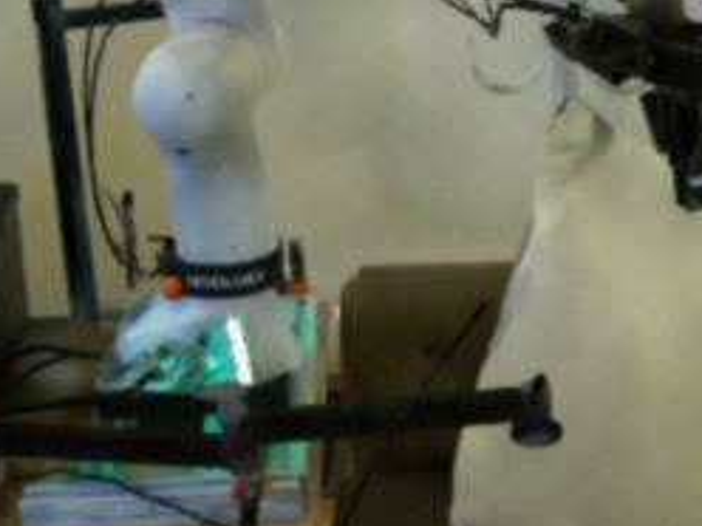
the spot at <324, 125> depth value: 3.43 m
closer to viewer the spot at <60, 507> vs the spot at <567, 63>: the spot at <60, 507>
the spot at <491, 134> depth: 3.41 m
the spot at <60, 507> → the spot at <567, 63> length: 1.03 m
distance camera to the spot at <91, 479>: 1.72 m
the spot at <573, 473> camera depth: 1.57 m
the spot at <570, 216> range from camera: 1.57 m
